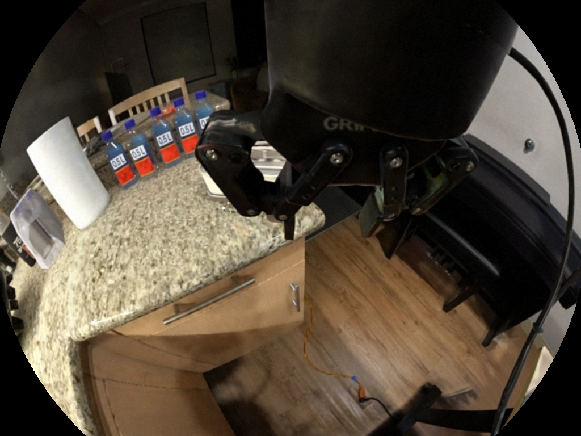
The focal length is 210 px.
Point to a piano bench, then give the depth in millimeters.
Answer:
[460,219], 783 millimeters

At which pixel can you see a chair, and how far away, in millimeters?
[150, 92], 790 millimeters

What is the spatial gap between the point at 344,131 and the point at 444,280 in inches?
58.56

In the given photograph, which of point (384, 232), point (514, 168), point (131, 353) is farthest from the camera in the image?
point (384, 232)

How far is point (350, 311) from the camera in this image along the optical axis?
1023 mm

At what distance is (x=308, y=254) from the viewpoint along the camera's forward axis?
1307mm

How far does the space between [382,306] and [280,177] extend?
1169 millimetres

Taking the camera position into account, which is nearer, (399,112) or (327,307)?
(399,112)

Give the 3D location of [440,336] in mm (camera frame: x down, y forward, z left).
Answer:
(683, 826, -866)

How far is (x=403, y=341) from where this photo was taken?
858 millimetres

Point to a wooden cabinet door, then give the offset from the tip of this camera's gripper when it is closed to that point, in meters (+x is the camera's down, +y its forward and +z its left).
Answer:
(223,321), offset (0.260, 0.301, 0.205)

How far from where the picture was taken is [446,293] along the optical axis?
100.1 centimetres

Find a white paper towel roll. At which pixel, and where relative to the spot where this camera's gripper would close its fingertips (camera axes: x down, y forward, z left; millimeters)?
(76, 182), offset (-100, 138, 568)

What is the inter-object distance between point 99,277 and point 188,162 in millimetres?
386

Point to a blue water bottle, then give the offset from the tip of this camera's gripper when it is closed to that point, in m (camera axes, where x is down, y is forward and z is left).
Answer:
(140, 140), offset (-0.212, 0.237, 0.420)

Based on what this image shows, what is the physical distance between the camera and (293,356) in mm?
876

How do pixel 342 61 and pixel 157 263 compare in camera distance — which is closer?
pixel 342 61

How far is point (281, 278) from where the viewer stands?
18.91 inches

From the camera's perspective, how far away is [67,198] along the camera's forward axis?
11.69 inches

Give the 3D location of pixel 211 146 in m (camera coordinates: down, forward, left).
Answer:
(-0.028, 0.072, 0.031)

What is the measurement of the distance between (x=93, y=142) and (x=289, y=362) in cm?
123.2

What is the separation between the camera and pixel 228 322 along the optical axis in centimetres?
49.0
